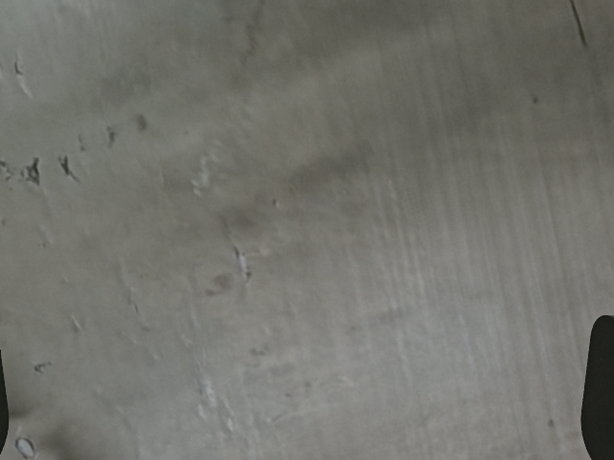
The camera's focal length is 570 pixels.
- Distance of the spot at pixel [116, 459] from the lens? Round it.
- About 23 centimeters.
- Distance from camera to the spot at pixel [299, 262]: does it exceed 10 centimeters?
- Yep.
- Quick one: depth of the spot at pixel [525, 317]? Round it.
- About 21 centimeters.
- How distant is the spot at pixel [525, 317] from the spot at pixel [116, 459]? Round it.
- About 17 centimeters.
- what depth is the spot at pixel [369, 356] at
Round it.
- About 22 centimeters.
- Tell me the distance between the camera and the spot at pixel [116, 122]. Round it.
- About 22 centimeters.
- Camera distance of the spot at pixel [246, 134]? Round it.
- About 21 centimeters.
